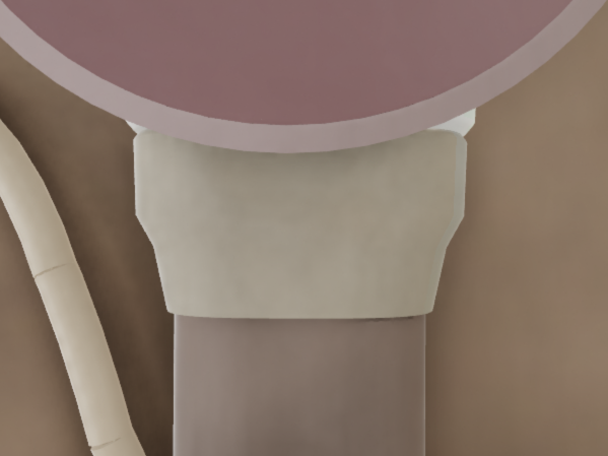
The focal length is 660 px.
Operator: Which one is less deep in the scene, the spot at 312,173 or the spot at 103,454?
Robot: The spot at 312,173.
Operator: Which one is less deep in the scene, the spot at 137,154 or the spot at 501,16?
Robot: The spot at 501,16.
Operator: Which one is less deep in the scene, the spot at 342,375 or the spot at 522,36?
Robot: The spot at 522,36.
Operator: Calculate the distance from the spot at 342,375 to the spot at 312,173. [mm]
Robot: 36 millimetres.
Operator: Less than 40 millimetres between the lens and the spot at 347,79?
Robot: No.
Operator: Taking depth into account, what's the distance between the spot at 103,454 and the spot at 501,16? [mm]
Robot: 121 millimetres.
